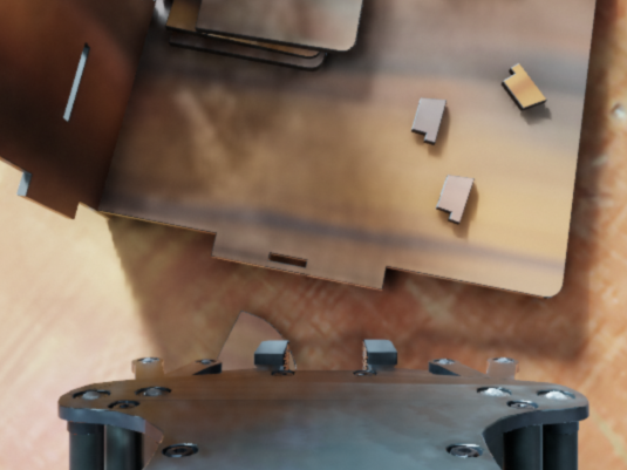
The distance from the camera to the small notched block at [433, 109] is 22.4 centimetres.
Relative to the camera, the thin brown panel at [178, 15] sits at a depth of 22.9 centimetres.
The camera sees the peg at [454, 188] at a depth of 21.8 centimetres.
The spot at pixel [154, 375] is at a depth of 13.4 centimetres.
